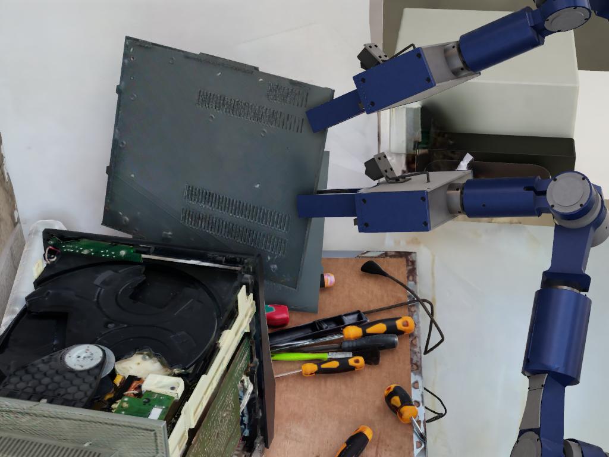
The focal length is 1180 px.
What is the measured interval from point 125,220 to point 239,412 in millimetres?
292

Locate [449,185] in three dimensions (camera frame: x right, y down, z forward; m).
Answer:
(0.160, -0.048, 1.308)

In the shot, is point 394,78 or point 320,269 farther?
point 320,269

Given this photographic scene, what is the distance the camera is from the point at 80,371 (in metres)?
1.244

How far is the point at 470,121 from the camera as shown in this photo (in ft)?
6.739

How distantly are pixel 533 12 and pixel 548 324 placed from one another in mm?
321

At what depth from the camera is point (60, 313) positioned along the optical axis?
1356mm

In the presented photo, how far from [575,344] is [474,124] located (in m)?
0.896

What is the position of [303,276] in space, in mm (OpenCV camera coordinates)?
(-1, 74, 1795)

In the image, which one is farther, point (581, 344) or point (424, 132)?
point (424, 132)

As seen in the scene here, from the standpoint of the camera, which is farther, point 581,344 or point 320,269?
point 320,269

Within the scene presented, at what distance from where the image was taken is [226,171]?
4.715ft

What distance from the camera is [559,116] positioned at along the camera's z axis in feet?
6.642

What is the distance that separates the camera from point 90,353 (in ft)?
4.158

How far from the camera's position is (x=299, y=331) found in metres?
1.746

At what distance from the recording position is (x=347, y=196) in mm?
1349

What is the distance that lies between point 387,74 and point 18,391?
1.652 ft
